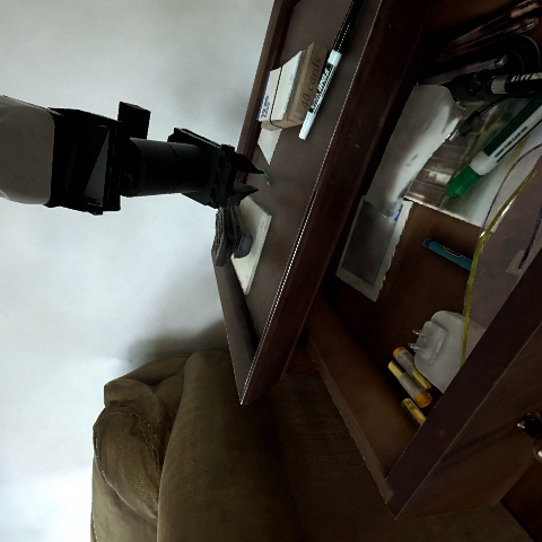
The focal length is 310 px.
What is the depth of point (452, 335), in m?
0.250
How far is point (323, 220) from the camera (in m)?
0.273
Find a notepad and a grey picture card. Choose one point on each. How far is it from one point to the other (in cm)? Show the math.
Notepad: at (295, 96), depth ≈ 37.4 cm
Grey picture card: at (363, 272), depth ≈ 39.5 cm
Gap in the image plane ≈ 22.7 cm
Depth gap = 39.5 - 37.4 = 2.1 cm
Straight-line distance = sqrt(gap in the image plane^2 + depth gap^2) = sqrt(22.7^2 + 2.1^2) = 22.8 cm
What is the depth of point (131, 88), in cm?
56.8
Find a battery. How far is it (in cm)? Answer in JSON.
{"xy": [403, 357], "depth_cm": 29.7}
